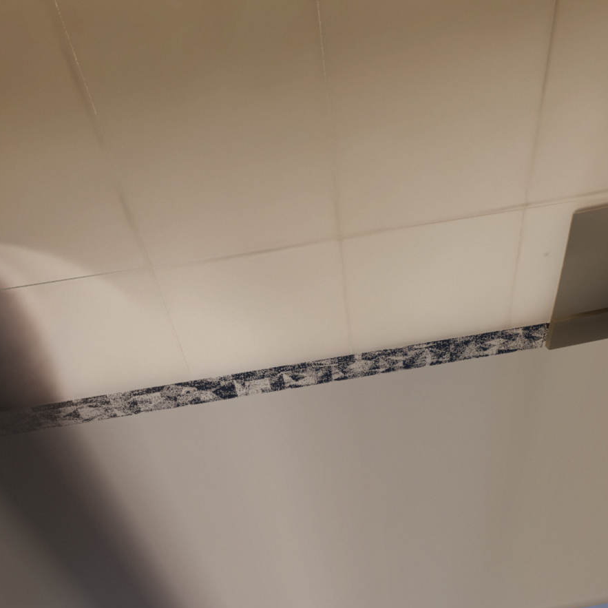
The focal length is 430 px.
camera to point column 24, row 408 distance pls
Spell it out.
Five hundred twenty-eight millimetres

Can you measure point column 592, row 260 to point column 24, row 408? Spell it out.
Six hundred ninety-seven millimetres

So how far is point column 595, row 214 from point column 557, row 345? Spell it out.
One hundred seventy-four millimetres

